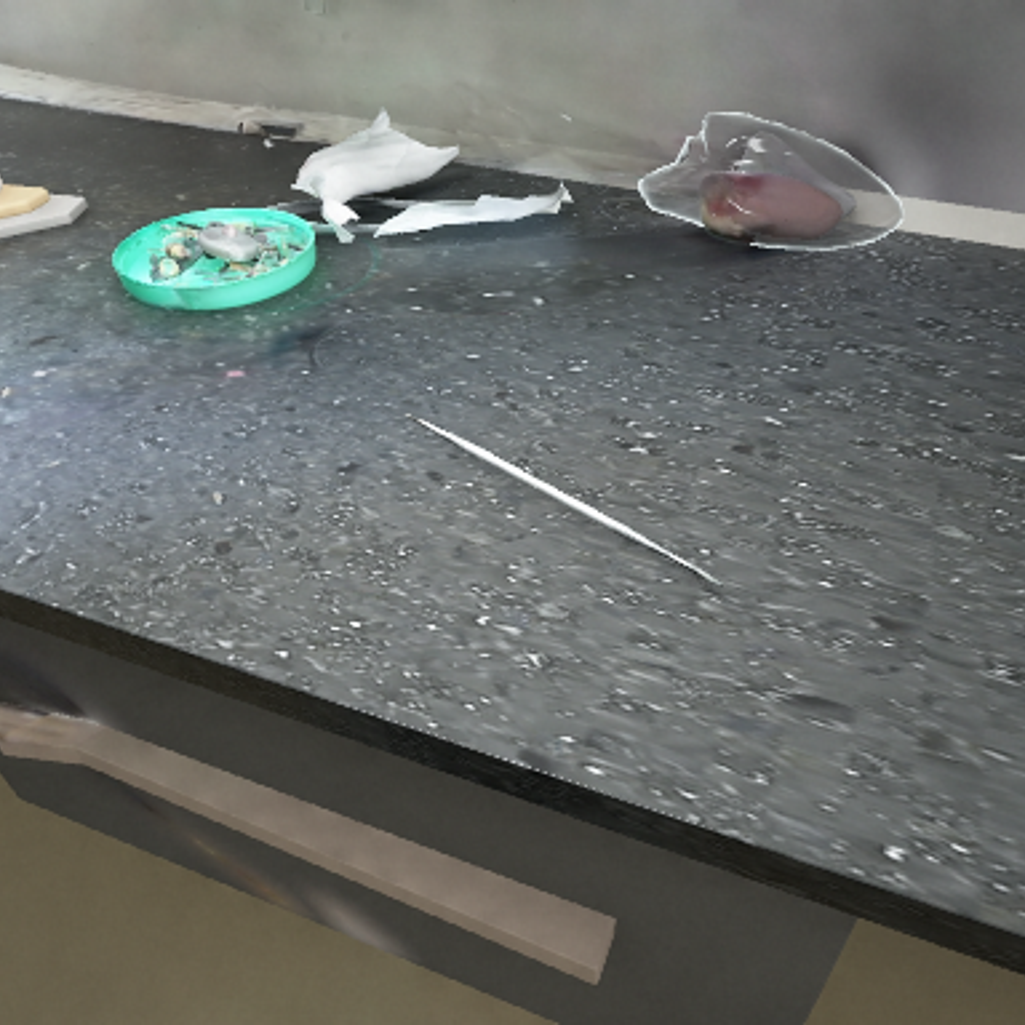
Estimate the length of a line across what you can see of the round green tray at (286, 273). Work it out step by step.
True size ≈ 11.7 cm
Edges: (112, 258), (314, 258)
Size in the image = 314 − 112 = 202 px
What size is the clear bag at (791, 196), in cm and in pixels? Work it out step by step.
True size ≈ 14.4 cm
Edges: (680, 152), (885, 234)
Size in the image = √((885 − 680)² + (234 − 152)²) = 221 px
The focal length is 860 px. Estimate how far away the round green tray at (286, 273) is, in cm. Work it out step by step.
Distance from the camera = focal length × true size / size in the image = 860 × 11.7 / 202 = 49.8 cm
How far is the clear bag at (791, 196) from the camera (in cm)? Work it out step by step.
Distance from the camera = focal length × true size / size in the image = 860 × 14.4 / 221 = 56.0 cm
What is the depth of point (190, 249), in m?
0.519
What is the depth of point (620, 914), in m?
0.337
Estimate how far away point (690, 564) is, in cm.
33.0
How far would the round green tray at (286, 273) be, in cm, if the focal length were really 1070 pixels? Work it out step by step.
Distance from the camera = focal length × true size / size in the image = 1070 × 11.7 / 202 = 62.0 cm
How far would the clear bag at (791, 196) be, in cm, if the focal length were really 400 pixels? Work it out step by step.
Distance from the camera = focal length × true size / size in the image = 400 × 14.4 / 221 = 26.1 cm
